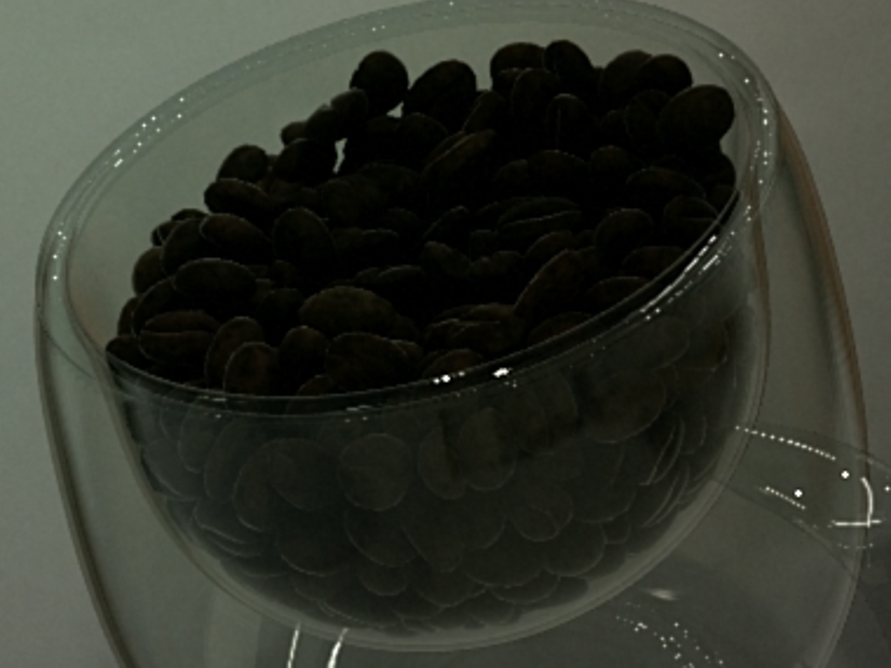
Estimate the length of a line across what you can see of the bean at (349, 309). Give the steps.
True span ≈ 1.0 cm
Edge pixels: (307, 303), (395, 316)
Span in pixels = √((395 − 307)² + (316 − 303)²) = 89 px
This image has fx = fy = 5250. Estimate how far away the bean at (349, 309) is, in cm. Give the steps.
Depth = focal length × true span / span in pixels = 5250 × 1.0 / 89 = 59.0 cm
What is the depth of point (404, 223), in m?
0.621
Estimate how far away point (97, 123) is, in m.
0.796
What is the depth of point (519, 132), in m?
0.627
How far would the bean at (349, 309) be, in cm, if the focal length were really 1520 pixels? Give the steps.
Depth = focal length × true span / span in pixels = 1520 × 1.0 / 89 = 17.1 cm
